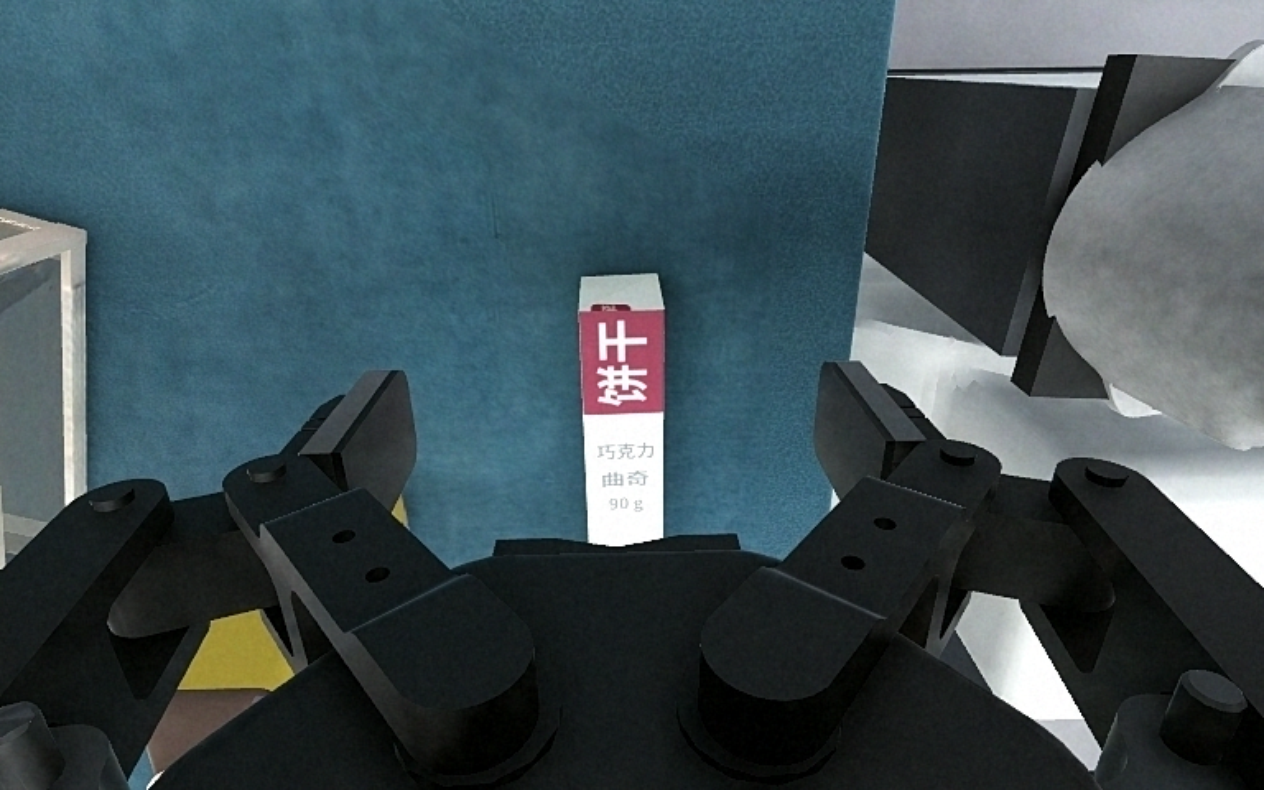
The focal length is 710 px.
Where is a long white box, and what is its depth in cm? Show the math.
Pixel: (631, 385)
Endpoints: (582, 409), (663, 409)
Size in the image = 663 - 582 = 81 px
Actual size ≈ 4.1 cm
Distance from the camera = focal length × actual size / size in the image = 710 × 4.1 / 81 = 35.9 cm
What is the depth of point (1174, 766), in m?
0.067
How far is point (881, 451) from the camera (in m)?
0.114
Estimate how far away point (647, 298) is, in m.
0.348
